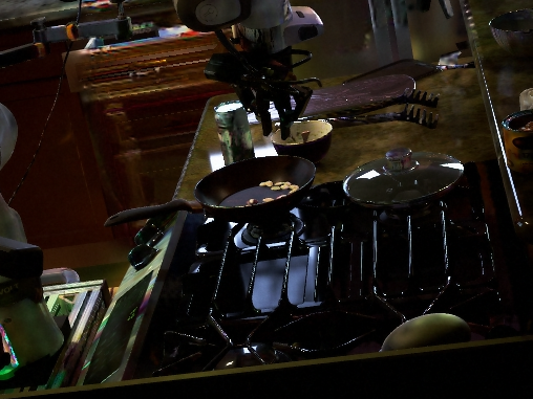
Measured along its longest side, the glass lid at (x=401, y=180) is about 0.19m.
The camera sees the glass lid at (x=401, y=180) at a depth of 2.05m.
